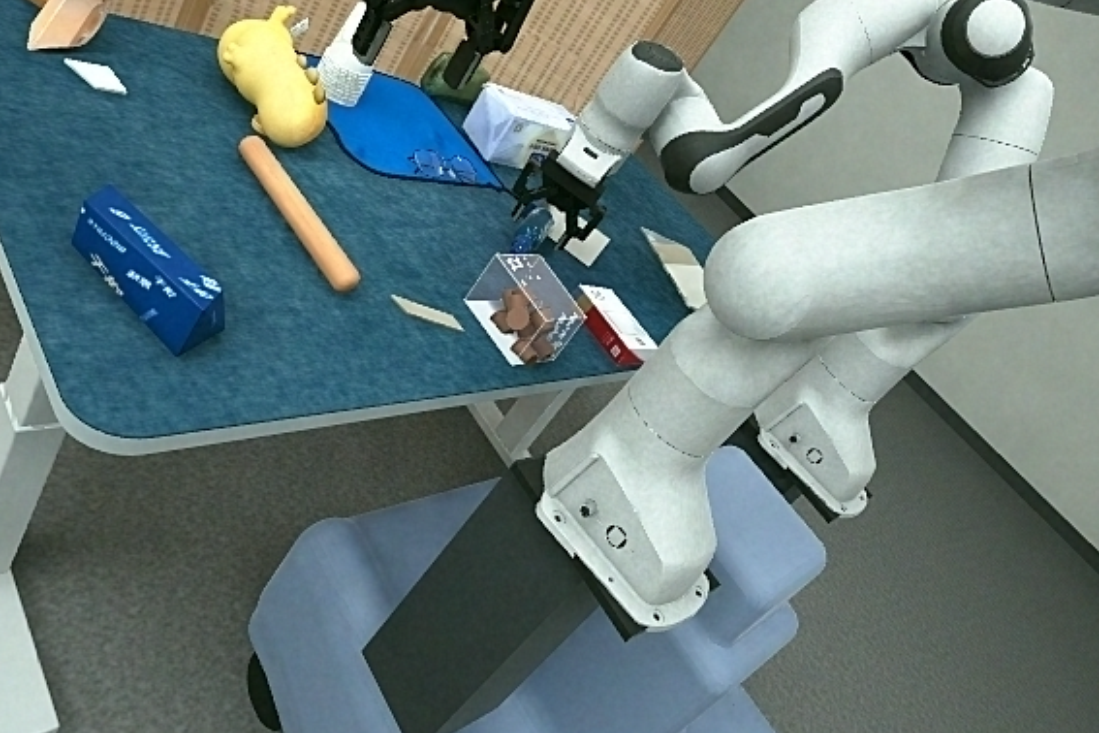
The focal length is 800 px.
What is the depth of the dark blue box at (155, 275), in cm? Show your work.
Physical span ≈ 15.7 cm
Opposite edges: (85, 199), (212, 337)
Span in pixels = √((212 − 85)² + (337 − 199)²) = 188 px
Distance from the camera = focal length × physical span / span in pixels = 800 × 15.7 / 188 = 66.8 cm
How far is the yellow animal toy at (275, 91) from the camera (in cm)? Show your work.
Physical span ≈ 18.0 cm
Opposite edges: (258, 19), (289, 147)
Span in pixels = √((289 − 258)² + (147 − 19)²) = 132 px
Distance from the camera = focal length × physical span / span in pixels = 800 × 18.0 / 132 = 109.1 cm
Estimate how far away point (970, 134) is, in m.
1.057
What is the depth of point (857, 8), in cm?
102.7
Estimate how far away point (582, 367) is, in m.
1.066
